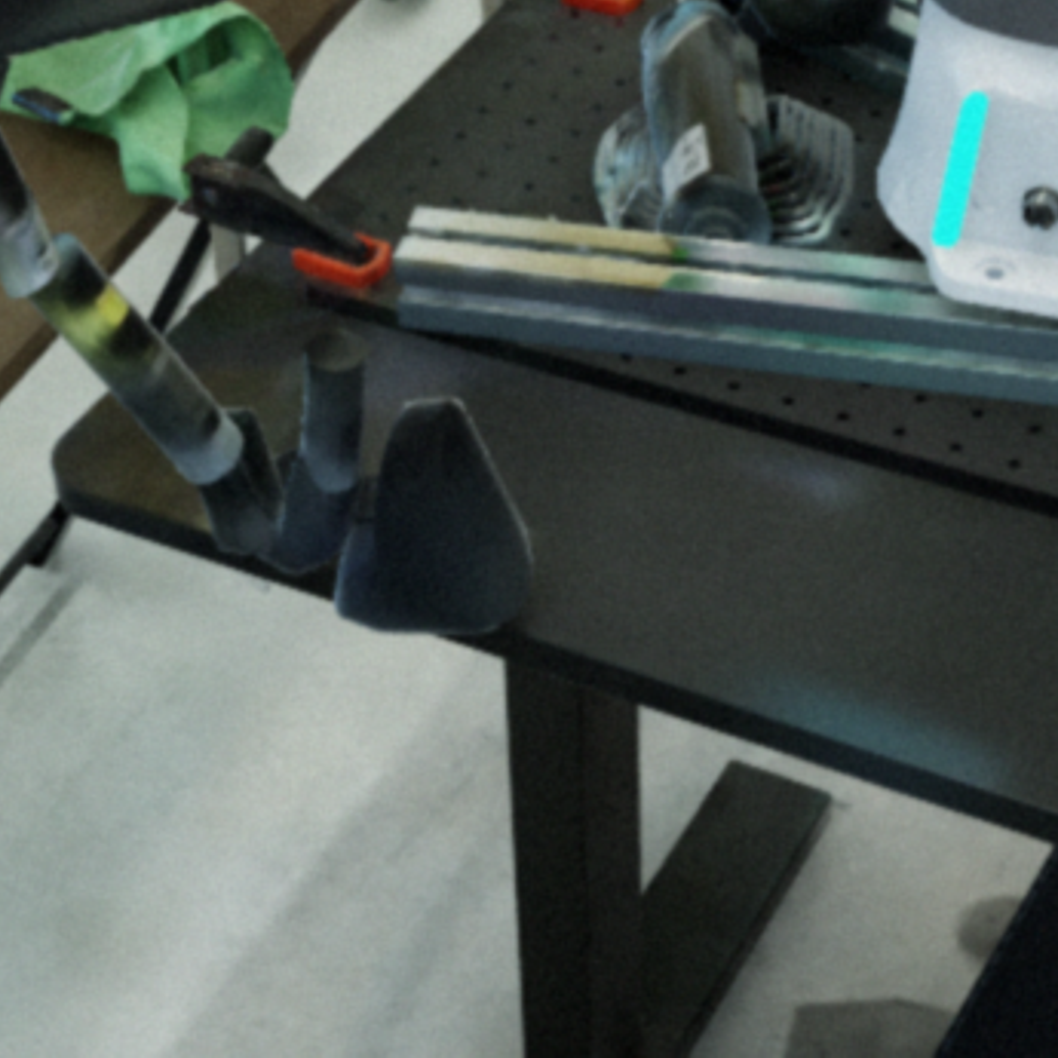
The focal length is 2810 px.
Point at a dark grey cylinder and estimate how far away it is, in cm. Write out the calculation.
Pixel: (709, 72)
Edges: (629, 111), (851, 136)
Apparent size = √((851 − 629)² + (136 − 111)²) = 223 px
True size ≈ 11.0 cm
Distance = focal length × true size / apparent size = 2810 × 11.0 / 223 = 138.6 cm
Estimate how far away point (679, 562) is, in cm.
113.3
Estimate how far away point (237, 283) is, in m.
1.302
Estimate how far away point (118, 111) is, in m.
1.390
